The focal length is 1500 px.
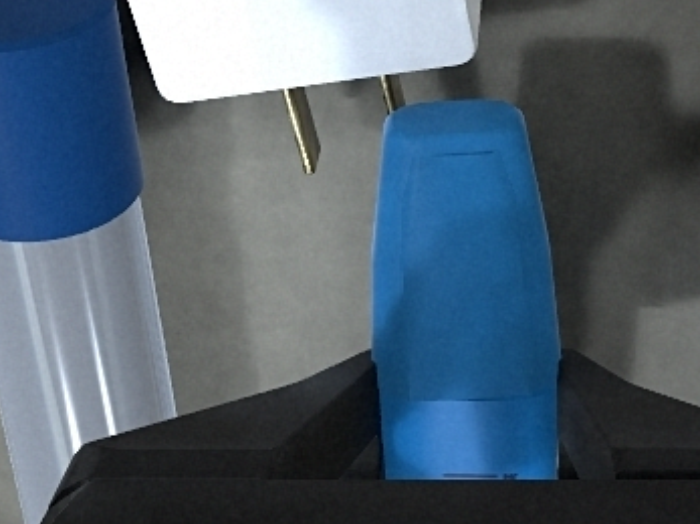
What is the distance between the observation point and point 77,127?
0.189m

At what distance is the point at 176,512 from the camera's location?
0.424ft

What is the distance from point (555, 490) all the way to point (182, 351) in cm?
11.7

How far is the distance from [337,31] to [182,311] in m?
0.070

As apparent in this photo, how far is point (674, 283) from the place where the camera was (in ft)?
0.719

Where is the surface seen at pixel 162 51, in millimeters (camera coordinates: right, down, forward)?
(-22, -25, 180)

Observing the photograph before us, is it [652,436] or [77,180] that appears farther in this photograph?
[77,180]

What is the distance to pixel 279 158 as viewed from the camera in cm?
21.4

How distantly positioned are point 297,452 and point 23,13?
7.3 cm

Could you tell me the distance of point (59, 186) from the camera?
0.192m

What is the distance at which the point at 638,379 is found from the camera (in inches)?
9.07

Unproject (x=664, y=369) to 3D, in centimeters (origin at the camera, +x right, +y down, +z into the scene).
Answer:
(4.9, 1.7, 22.9)

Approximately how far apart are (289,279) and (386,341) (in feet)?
0.130

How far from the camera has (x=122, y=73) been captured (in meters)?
0.194

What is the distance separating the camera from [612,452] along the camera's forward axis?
0.133 m

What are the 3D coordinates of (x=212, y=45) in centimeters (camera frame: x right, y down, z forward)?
(-1.6, -2.5, 17.9)

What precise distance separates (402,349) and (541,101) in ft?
0.136

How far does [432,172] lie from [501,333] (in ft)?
0.079

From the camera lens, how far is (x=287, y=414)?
15.4cm
